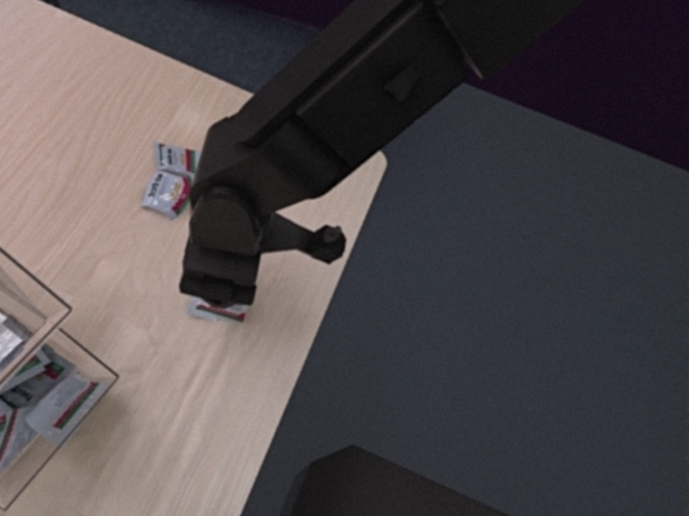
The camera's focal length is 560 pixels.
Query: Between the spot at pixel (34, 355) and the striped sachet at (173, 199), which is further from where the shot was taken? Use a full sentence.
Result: In this photo, of the striped sachet at (173, 199) and the spot at pixel (34, 355), the more distant one is the striped sachet at (173, 199).
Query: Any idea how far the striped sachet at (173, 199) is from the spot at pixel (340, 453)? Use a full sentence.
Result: In the real scene, the striped sachet at (173, 199) and the spot at pixel (340, 453) are separated by 0.610 m, point to point.
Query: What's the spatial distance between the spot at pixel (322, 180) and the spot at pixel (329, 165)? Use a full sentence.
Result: The spot at pixel (322, 180) and the spot at pixel (329, 165) are 0.012 m apart.
